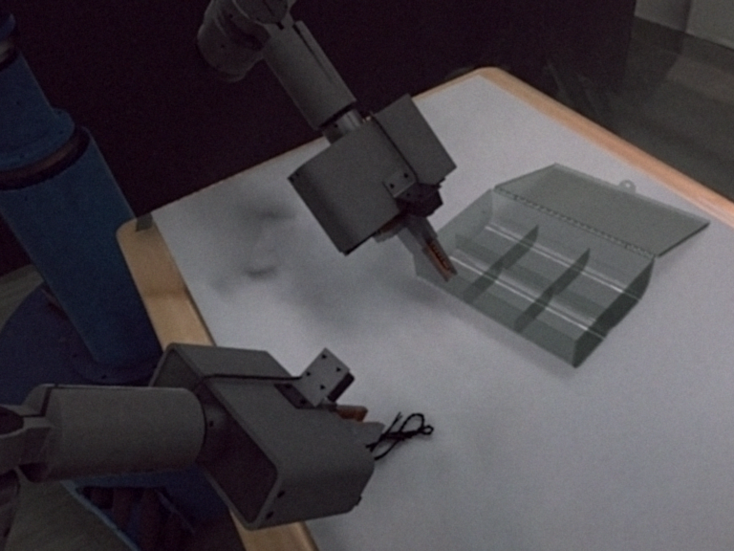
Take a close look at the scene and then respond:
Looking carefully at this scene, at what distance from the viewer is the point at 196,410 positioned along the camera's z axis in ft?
1.213

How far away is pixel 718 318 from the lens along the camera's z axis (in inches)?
23.17

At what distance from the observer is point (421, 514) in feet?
1.644

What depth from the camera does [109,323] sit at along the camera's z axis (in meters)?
1.031

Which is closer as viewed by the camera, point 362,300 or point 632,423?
point 632,423

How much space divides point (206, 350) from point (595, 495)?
30.3 cm

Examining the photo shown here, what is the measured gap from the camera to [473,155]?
81.3 centimetres

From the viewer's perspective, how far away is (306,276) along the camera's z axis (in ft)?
2.311

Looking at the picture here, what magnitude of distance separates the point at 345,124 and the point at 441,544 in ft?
1.153

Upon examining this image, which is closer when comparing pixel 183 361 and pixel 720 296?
pixel 183 361

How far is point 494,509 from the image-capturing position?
49.6cm

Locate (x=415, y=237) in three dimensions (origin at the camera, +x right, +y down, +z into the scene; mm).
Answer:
(44, -34, 601)

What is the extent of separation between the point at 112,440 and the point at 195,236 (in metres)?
0.481

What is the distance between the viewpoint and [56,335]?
3.902 feet

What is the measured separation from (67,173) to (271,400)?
0.601 m

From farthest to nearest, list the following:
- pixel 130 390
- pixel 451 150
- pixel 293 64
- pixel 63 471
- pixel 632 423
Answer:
pixel 451 150 → pixel 293 64 → pixel 632 423 → pixel 130 390 → pixel 63 471

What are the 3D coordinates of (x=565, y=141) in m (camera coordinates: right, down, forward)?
(0.240, -0.162, 0.805)

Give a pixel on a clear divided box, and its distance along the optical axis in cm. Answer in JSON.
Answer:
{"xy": [567, 275], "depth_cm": 62.3}
